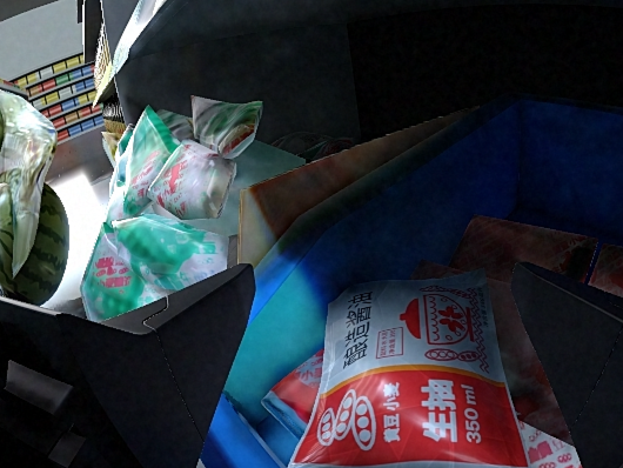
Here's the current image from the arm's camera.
Say how much deeper point (183, 79) sits than point (431, 456).
(A) 22.1 cm (B) 36.9 cm
=> B
Which of point (483, 167) and the bagged watermelon seen at (39, 133) is the camera farther from?
(A) the bagged watermelon seen at (39, 133) (B) point (483, 167)
=> A
Report the depth value at point (500, 453).
(A) 11.5 cm (B) 6.0 cm (C) 3.2 cm
=> A
